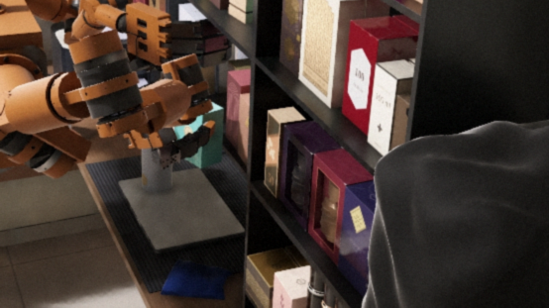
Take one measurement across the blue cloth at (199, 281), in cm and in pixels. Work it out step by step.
Physical span ≈ 13.5 cm
Opposite edges: (167, 276), (222, 286)
Span in pixels = √((222 - 167)² + (286 - 276)²) = 56 px
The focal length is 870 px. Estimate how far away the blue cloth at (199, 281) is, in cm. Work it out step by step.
Depth = focal length × physical span / span in pixels = 870 × 13.5 / 56 = 209.7 cm
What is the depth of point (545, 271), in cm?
99.9
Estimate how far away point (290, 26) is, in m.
1.63
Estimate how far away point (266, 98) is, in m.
1.77
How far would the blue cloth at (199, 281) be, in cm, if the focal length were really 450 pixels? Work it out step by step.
Depth = focal length × physical span / span in pixels = 450 × 13.5 / 56 = 108.5 cm
